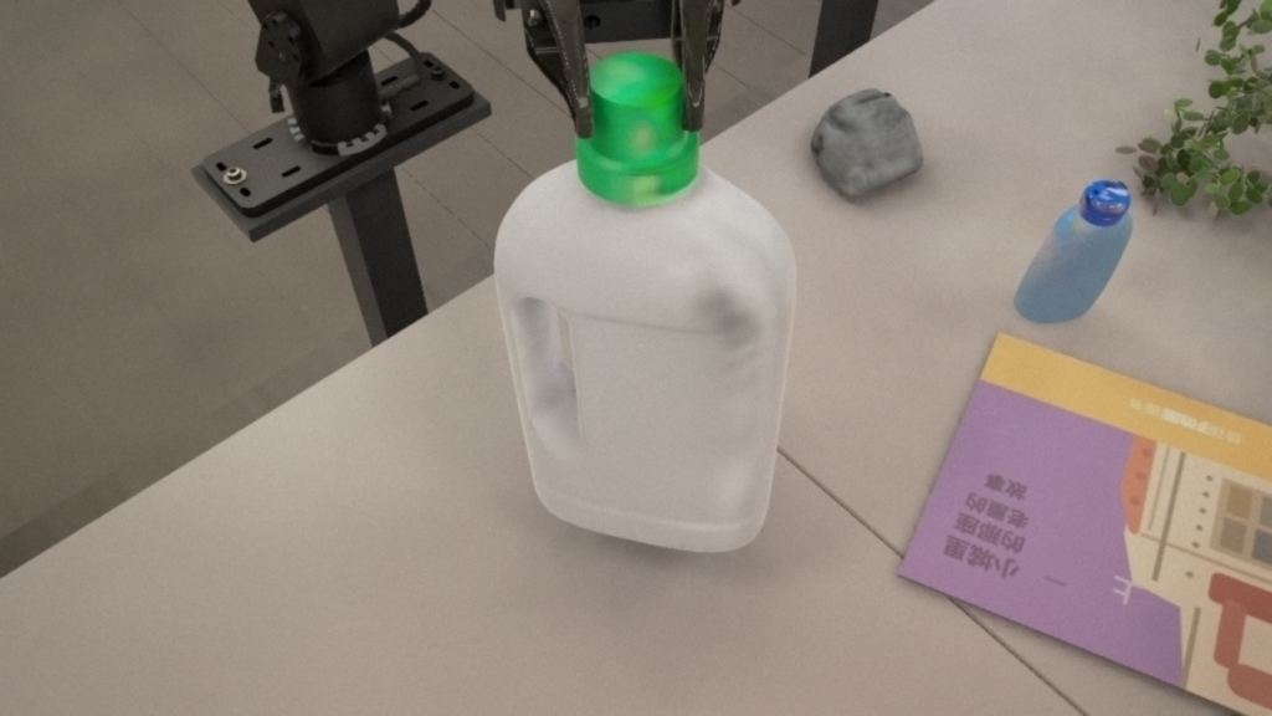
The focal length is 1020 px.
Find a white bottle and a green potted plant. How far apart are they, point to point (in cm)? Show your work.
White bottle: at (649, 347), depth ≈ 40.8 cm
Green potted plant: at (1258, 85), depth ≈ 68.5 cm
Difference across the image ≈ 45.0 cm
Depth difference = 68.5 − 40.8 = 27.7 cm
Distance = √(difference across the image² + depth difference²) = √(45.0² + 27.7²) = 52.8 cm
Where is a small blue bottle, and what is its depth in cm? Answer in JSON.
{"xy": [1080, 247], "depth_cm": 61.1}
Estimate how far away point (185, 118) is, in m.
1.894
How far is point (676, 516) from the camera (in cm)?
49.1
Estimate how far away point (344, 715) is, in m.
0.515
